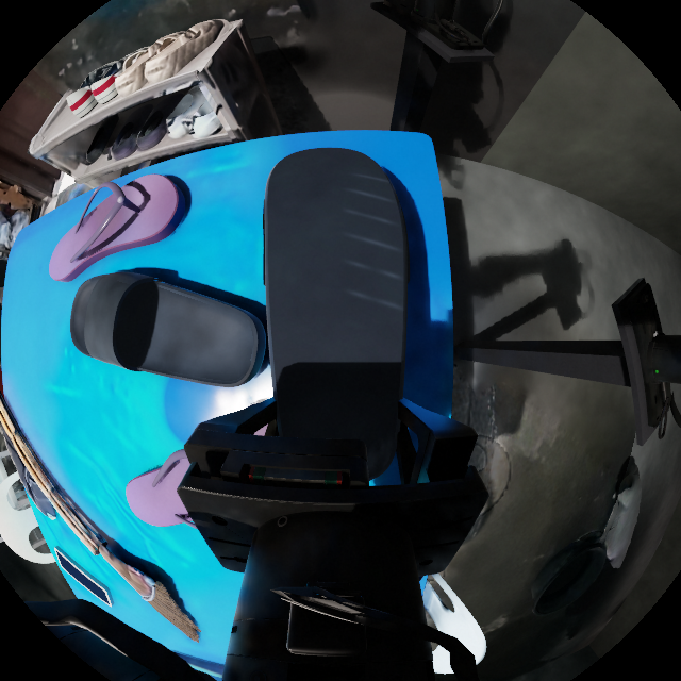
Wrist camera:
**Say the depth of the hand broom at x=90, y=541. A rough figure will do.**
About 23 cm

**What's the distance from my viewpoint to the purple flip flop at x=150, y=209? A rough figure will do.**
About 24 cm

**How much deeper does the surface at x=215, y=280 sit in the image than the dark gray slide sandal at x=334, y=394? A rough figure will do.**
About 10 cm

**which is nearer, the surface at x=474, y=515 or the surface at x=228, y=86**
The surface at x=474, y=515

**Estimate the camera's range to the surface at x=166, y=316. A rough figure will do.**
About 24 cm

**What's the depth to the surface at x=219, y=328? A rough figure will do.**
About 23 cm

